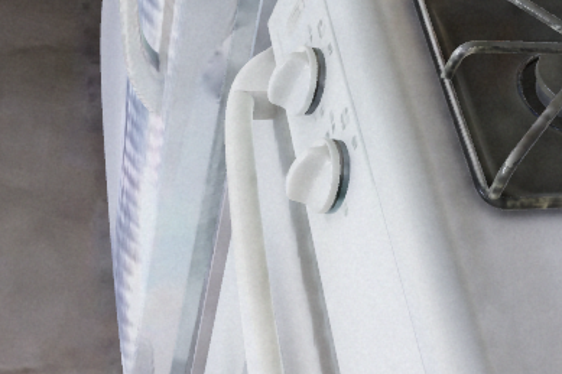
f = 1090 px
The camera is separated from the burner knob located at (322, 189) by 725 millimetres.
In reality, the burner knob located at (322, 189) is 41 millimetres wide.
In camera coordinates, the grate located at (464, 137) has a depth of 698 millimetres.
